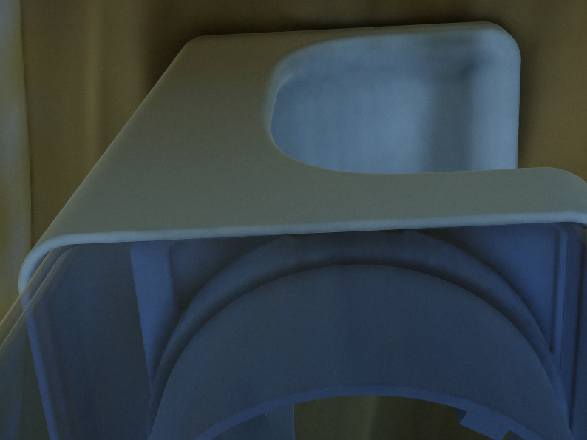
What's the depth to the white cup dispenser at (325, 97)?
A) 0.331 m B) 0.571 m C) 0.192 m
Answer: A)
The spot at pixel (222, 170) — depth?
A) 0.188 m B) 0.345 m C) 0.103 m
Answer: A)
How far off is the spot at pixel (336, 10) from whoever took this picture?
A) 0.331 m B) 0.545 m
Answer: A)
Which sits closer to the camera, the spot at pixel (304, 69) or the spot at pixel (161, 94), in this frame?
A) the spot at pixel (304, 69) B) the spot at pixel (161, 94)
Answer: B)
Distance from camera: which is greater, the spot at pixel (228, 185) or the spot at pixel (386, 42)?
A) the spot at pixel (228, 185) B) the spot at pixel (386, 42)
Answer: B)
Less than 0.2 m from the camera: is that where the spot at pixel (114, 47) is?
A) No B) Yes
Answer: A)
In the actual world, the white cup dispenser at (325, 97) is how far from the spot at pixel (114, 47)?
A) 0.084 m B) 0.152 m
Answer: A)
